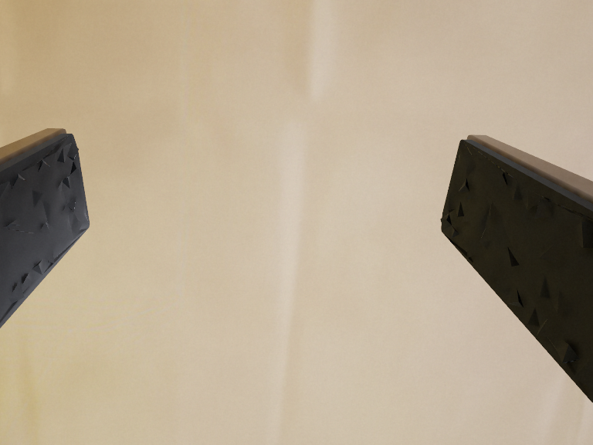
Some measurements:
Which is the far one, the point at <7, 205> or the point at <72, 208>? the point at <72, 208>
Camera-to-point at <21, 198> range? 65 mm
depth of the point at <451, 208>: 95 mm
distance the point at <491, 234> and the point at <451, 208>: 17 mm
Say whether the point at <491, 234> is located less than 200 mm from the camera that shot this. yes
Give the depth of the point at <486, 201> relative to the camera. 81 mm
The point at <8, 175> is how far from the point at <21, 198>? 5 mm
